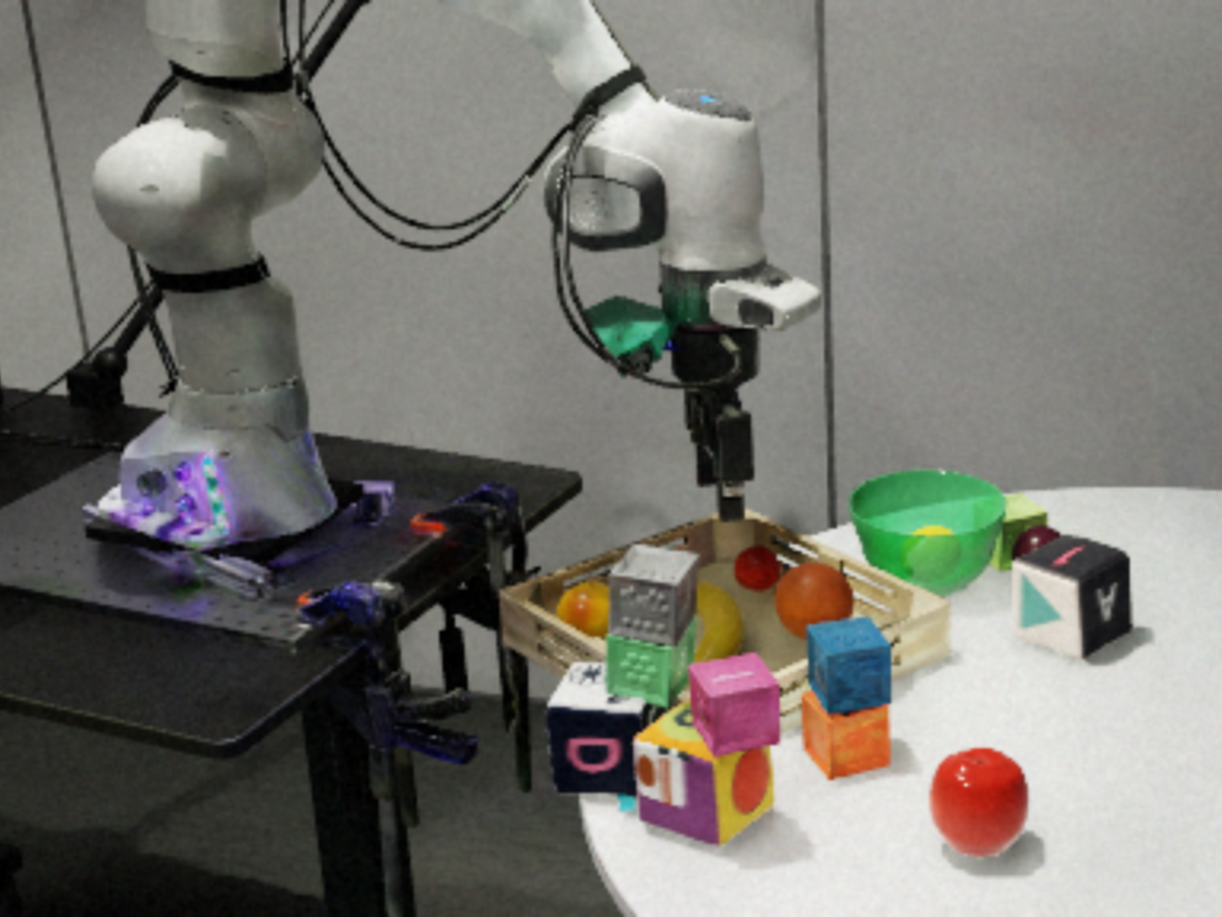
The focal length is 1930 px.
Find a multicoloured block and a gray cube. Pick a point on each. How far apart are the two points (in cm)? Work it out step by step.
Multicoloured block: pixel (679, 797), depth ≈ 145.5 cm
Gray cube: pixel (669, 590), depth ≈ 147.1 cm
Gap across the image ≈ 15.5 cm
Depth gap = 147.1 − 145.5 = 1.6 cm
Distance = √(gap across the image² + depth gap²) = √(15.5² + 1.6²) = 15.6 cm
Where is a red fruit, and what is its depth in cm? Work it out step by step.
Location: (965, 810)
Edges: (980, 749), (980, 856)
Apparent size = 856 − 749 = 107 px
True size ≈ 7.8 cm
Depth = focal length × true size / apparent size = 1930 × 7.8 / 107 = 140.7 cm
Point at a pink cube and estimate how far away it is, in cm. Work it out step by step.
Location: (733, 717)
Edges: (727, 659), (743, 750)
Apparent size = √((743 − 727)² + (750 − 659)²) = 92 px
True size ≈ 7.0 cm
Depth = focal length × true size / apparent size = 1930 × 7.0 / 92 = 146.8 cm
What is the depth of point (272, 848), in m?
2.791
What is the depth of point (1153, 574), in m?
1.864
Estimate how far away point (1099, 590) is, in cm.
169.5
